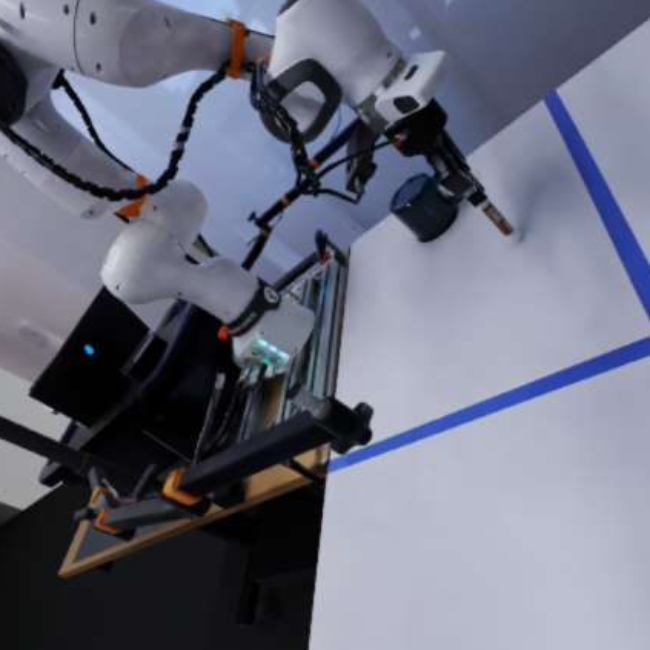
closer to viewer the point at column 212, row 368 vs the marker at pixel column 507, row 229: marker at pixel column 507, row 229
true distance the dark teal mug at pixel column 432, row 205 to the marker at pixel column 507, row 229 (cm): 19.5
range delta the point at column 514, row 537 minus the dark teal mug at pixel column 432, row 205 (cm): -39.8
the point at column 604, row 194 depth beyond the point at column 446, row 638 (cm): 19.1
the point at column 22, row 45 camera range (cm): 57.8
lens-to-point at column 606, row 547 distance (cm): 43.9
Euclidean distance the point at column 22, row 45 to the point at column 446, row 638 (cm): 82.3
